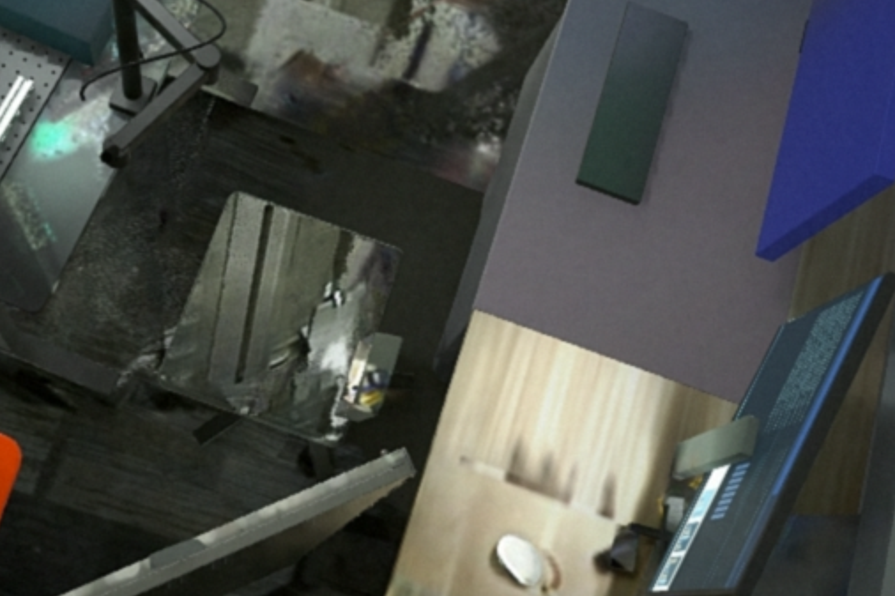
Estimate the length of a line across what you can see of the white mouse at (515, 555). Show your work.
Actual size ≈ 9.7 cm
Edges: (500, 540), (539, 578)
Size in the image = √((539 - 500)² + (578 - 540)²) = 54 px
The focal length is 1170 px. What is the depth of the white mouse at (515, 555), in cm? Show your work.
Depth = focal length × actual size / size in the image = 1170 × 9.7 / 54 = 210.2 cm
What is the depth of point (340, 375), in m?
2.46
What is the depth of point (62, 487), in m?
2.79
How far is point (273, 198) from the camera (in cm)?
309.2
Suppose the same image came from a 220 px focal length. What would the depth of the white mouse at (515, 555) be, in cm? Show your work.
Depth = focal length × actual size / size in the image = 220 × 9.7 / 54 = 39.5 cm
